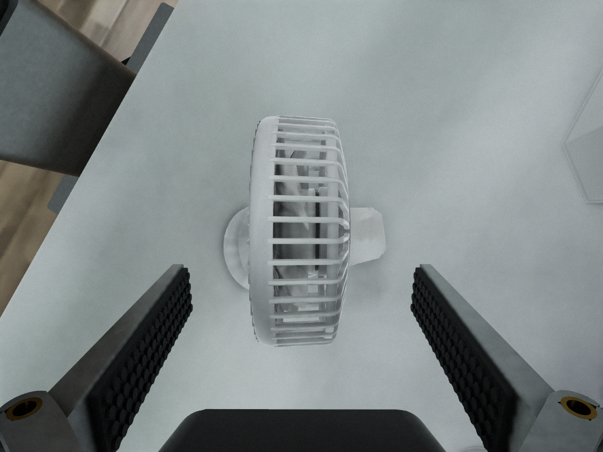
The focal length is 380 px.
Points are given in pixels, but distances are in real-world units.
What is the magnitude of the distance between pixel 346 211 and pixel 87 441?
132 mm

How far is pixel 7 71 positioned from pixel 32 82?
2.3 cm

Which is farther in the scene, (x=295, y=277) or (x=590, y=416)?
(x=295, y=277)

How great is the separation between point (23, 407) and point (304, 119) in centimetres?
16.4

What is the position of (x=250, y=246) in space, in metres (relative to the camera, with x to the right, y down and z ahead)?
(-0.022, 0.009, 0.166)

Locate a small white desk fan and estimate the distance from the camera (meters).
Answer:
(298, 248), 0.208 meters

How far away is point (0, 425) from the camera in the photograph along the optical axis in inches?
2.81

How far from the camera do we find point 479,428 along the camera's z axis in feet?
0.321

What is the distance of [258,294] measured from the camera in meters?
0.171

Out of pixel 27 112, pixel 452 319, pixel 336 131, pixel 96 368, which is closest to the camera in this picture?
pixel 96 368

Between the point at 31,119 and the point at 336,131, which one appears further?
the point at 31,119

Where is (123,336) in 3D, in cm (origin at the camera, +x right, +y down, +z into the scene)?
(-5.0, 3.1, 10.7)

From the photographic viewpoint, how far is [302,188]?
228 millimetres

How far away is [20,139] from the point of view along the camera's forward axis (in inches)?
13.63

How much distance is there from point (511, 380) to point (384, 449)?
3.08 inches

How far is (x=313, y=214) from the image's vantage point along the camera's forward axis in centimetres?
20.7

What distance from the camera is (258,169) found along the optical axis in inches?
6.74

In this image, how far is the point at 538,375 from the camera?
0.300 ft
